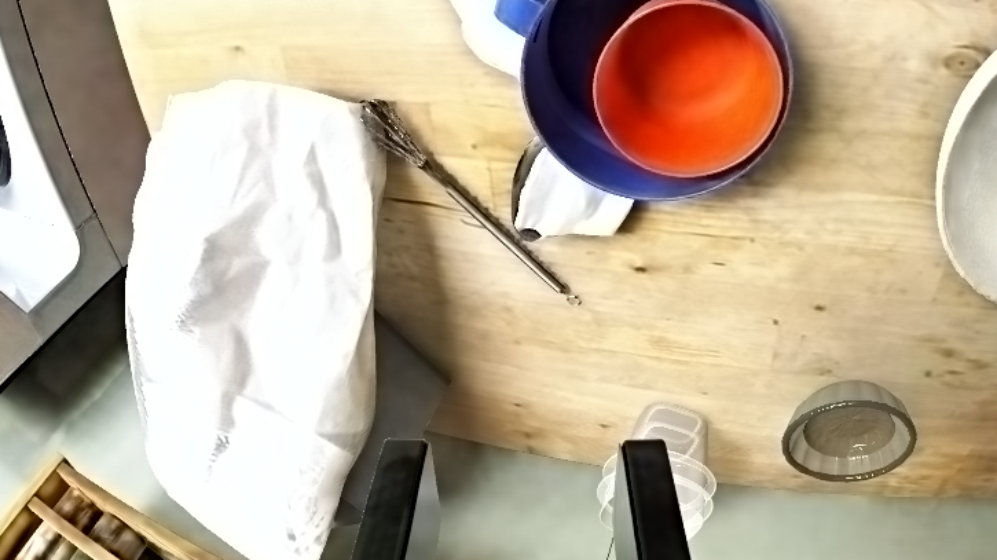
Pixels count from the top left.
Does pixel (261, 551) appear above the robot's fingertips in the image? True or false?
False
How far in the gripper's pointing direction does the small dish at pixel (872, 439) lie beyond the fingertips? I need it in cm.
20.3 centimeters
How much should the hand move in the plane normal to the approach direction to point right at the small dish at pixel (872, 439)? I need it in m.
Right 0.221 meters, down 0.205 meters
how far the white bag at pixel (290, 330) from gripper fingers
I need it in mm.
273 millimeters
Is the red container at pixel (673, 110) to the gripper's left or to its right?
Right
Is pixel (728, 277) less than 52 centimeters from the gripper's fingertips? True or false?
True
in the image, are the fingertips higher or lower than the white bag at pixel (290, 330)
Lower
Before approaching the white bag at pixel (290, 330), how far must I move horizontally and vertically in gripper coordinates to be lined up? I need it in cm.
Left 14.0 centimeters, down 11.3 centimeters
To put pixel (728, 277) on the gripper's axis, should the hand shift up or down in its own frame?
Down
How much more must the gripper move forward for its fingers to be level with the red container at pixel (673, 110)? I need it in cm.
20.4 centimeters
